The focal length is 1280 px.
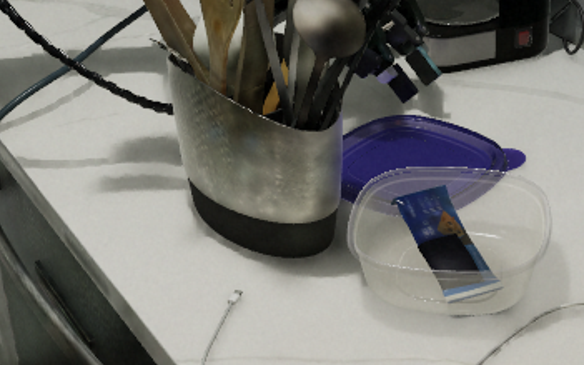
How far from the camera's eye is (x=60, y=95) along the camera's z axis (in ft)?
4.697

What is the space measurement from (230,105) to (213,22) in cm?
7.1

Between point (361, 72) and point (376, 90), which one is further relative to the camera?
point (376, 90)

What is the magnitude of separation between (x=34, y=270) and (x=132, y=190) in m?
0.270

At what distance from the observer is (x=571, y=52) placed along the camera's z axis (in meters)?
1.435

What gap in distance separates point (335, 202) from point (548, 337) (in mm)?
217

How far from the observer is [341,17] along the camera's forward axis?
1004 millimetres

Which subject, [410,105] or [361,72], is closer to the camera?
[361,72]

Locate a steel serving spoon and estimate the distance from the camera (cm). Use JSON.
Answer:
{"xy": [325, 5], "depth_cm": 100.2}

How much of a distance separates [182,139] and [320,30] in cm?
20.0

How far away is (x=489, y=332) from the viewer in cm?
102.0

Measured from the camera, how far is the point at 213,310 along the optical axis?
106.6 centimetres

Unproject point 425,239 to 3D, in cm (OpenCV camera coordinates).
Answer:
(11.3, 4.8, 108.6)

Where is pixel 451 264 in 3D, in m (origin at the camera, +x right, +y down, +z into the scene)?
(0.132, 0.067, 1.058)

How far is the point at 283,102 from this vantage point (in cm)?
108.1

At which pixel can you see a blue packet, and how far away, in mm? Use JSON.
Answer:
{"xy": [443, 229], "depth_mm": 1092}

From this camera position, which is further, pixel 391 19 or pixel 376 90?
pixel 376 90

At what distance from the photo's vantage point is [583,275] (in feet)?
3.540

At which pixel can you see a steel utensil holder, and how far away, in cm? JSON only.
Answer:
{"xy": [260, 187], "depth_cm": 108.4}

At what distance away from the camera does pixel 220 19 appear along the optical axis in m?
1.027
